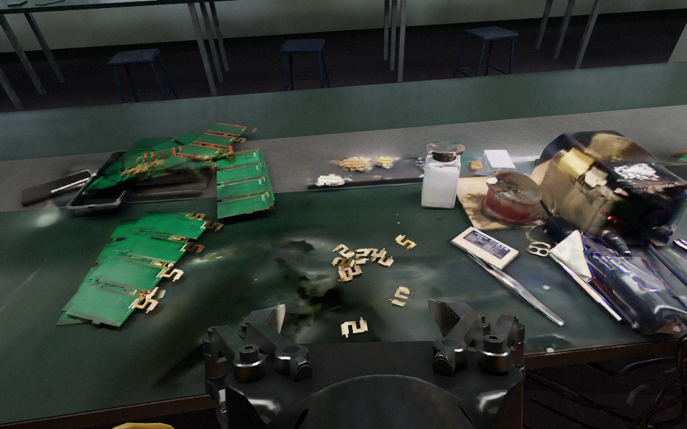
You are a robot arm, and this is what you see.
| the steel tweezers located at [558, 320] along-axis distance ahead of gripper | 6.5 inches |
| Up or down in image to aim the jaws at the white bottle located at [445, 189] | Up |
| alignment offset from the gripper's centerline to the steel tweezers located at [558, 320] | Right 9.1 inches, then down 2.7 inches |
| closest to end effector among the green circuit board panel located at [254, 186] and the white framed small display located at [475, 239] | The white framed small display |
